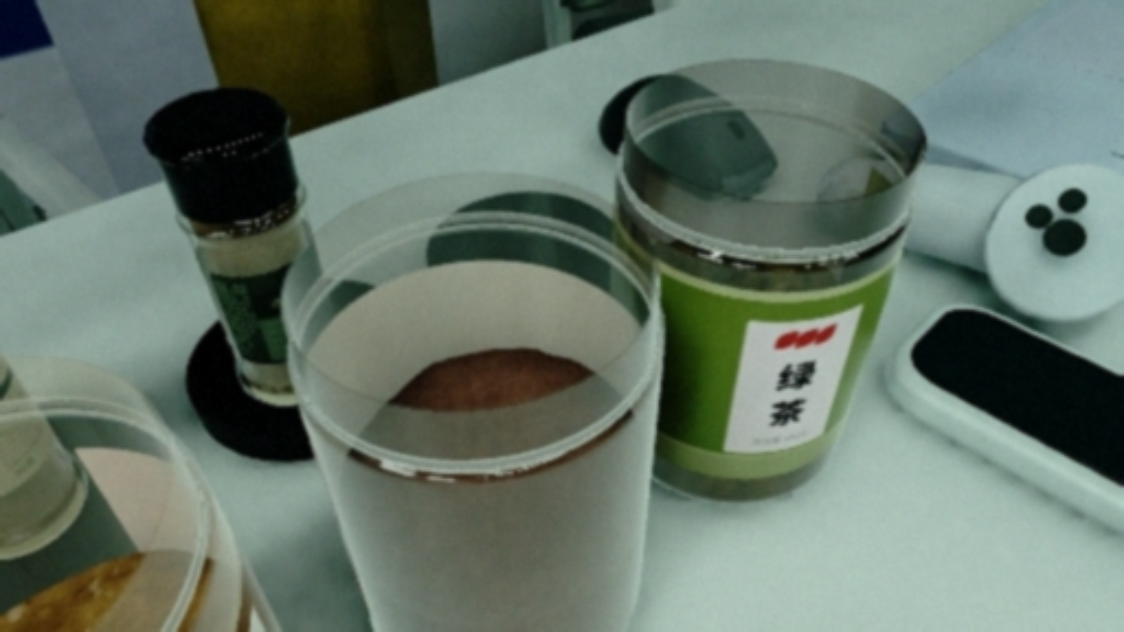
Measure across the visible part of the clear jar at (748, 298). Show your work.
Real size: about 13.9 cm
Opposite edges: (716, 502), (786, 61)
Size in pixels = sqrt((786 - 716)^2 + (502 - 61)^2) = 447 px
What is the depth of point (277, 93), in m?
0.696
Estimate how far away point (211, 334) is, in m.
0.314
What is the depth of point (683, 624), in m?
0.238
